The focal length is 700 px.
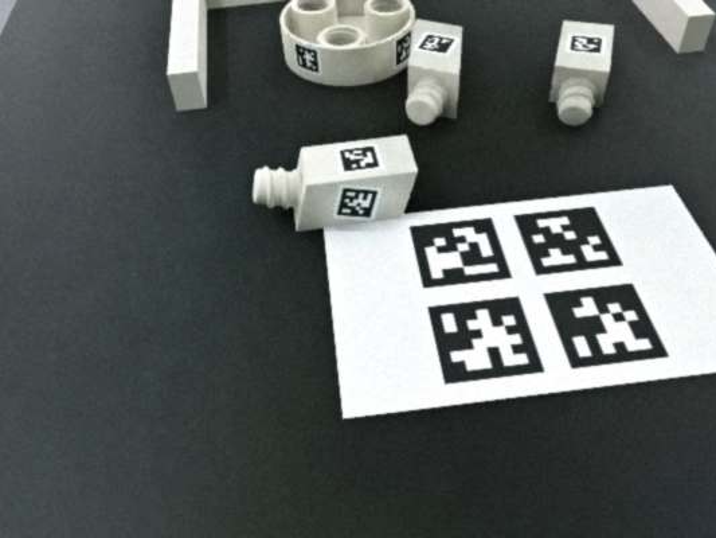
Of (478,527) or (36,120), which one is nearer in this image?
(478,527)

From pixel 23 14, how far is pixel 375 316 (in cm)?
45.3

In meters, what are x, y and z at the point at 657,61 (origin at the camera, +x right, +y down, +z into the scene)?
(0.219, -0.151, 0.509)

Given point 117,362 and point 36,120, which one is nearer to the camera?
point 117,362

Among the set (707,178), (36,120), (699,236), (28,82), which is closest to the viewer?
(699,236)

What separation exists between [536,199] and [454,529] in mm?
206

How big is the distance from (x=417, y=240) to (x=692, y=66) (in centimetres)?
26.7

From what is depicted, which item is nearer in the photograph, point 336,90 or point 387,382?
point 387,382

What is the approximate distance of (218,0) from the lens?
0.59 metres

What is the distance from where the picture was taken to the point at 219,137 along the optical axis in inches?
18.51

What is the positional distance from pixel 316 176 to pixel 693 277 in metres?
0.21

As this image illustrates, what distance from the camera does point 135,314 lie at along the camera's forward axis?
0.37 metres

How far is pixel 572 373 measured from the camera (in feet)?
1.08

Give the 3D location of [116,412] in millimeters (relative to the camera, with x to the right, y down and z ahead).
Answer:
(-111, 66, 328)

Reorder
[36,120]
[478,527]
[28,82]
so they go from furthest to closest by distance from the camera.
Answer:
[28,82] → [36,120] → [478,527]

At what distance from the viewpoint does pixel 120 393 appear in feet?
1.10

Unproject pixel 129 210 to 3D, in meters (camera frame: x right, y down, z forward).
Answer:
(-0.136, -0.035, 0.424)

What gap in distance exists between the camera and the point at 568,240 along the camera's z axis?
388mm

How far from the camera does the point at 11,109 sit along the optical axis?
0.51m

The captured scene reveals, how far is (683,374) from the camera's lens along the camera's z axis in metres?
0.32

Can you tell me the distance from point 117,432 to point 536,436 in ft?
0.61

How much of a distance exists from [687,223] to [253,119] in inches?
11.15

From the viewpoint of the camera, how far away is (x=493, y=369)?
332 millimetres
